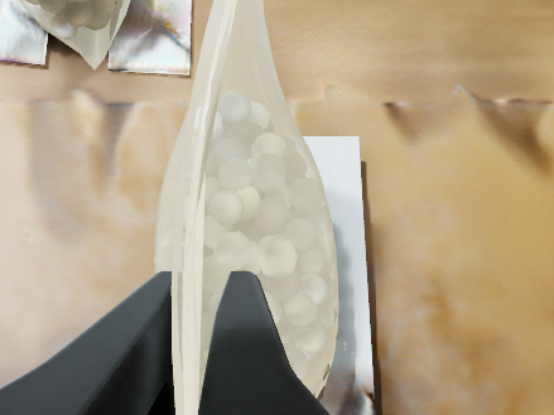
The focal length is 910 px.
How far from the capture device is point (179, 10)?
0.26 meters

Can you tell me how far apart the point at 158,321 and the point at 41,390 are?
0.02 m

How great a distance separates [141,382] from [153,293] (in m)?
0.01

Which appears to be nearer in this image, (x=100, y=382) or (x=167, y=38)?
(x=100, y=382)

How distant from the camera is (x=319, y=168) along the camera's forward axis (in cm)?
23.9

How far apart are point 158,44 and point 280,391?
0.627ft

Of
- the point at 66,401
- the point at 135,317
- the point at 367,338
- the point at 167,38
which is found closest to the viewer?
the point at 66,401

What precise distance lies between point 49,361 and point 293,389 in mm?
23

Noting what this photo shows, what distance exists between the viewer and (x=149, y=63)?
253mm

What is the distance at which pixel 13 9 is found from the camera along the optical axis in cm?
25.0

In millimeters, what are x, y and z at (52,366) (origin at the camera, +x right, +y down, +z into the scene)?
(-20, 14, 83)

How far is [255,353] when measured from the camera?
0.280 feet

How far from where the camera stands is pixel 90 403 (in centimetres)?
7.6

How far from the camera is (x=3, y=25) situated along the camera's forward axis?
9.79 inches

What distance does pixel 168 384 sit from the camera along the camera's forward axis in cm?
10.7

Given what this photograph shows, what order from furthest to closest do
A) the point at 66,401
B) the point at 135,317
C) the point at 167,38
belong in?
the point at 167,38 → the point at 135,317 → the point at 66,401

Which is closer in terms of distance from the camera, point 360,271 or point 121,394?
point 121,394

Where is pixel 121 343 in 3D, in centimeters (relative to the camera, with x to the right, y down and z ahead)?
(-1.5, 1.3, 8.9)

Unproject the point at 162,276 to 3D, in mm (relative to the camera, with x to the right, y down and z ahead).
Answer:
(-14, 8, 112)

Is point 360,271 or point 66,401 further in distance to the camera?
point 360,271

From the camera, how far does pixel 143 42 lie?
0.25m

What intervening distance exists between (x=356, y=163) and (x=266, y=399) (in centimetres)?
16.9

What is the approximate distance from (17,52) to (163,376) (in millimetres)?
167
